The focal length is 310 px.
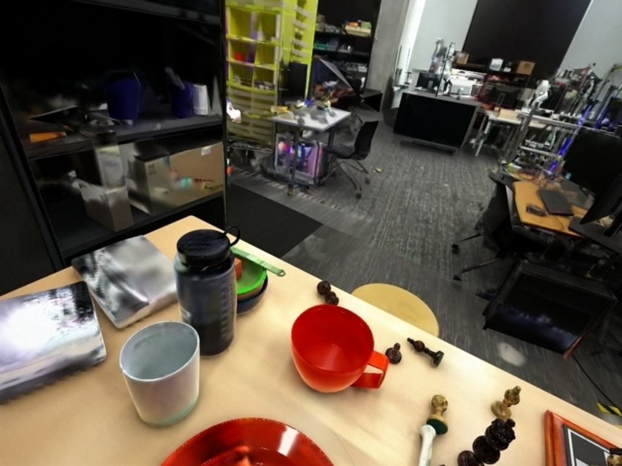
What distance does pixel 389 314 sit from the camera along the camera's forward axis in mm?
672

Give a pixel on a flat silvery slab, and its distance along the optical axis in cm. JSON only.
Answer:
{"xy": [133, 265], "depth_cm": 64.6}

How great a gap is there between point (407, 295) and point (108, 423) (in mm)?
1033

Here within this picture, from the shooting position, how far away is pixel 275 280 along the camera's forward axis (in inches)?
28.30

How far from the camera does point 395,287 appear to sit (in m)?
1.244

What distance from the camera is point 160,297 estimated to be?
0.588 metres

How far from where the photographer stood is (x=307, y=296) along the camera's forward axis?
2.253 feet

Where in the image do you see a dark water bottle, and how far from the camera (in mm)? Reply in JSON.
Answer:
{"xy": [199, 310], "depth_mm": 464}

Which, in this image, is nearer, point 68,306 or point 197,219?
point 68,306

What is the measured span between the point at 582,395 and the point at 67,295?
7.924 ft

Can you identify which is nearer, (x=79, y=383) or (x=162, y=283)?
(x=79, y=383)

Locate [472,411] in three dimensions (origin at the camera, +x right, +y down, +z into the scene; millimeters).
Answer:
(267, 295, 509)

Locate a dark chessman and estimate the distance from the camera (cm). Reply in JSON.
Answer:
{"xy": [434, 356], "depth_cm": 56.9}

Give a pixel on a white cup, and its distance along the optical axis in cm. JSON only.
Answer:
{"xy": [174, 360], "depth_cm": 47.7}

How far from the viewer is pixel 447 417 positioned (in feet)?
1.623

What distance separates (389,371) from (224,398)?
285 millimetres

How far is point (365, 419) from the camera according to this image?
0.474m

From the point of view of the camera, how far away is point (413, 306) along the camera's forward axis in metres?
1.168

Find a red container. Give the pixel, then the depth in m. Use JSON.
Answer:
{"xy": [327, 366], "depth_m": 0.542}

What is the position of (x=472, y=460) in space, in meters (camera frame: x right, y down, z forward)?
(0.223, 0.314, 0.424)

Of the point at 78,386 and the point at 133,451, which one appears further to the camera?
the point at 78,386

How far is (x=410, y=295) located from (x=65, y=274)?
1.085m
